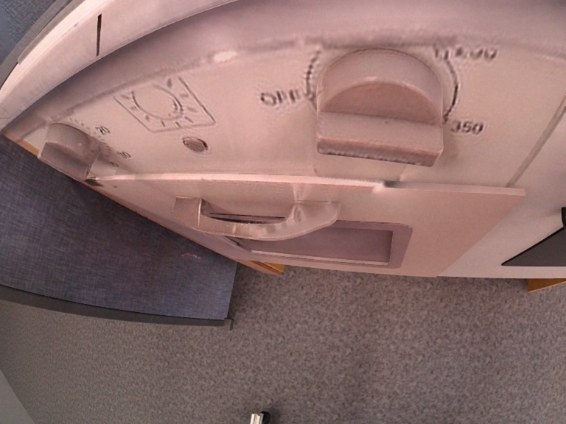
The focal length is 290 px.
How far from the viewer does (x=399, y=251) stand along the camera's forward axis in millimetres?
255

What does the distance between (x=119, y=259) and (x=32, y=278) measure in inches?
5.80

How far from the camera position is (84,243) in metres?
0.324

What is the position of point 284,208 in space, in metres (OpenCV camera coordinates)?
(0.001, -0.002, 0.200)

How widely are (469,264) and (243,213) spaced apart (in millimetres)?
269

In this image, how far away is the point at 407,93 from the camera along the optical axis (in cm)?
6.6

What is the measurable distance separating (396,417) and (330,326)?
0.264 metres

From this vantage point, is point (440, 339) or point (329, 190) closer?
point (329, 190)

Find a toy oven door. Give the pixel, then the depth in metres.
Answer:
(440, 226), 0.178 metres

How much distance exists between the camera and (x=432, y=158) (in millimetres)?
76

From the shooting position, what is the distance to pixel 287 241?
0.310 metres

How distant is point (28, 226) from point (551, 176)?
0.458 meters

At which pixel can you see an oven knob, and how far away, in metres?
(69,152), 0.138 metres

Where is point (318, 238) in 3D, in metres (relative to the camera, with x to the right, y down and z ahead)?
(0.034, 0.026, 0.279)

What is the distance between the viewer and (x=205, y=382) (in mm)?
637

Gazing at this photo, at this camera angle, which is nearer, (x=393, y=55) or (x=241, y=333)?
(x=393, y=55)

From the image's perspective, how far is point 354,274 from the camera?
62.4 cm

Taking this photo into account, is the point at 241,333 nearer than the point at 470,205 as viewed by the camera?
No

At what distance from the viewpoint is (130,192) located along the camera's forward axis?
0.745 ft
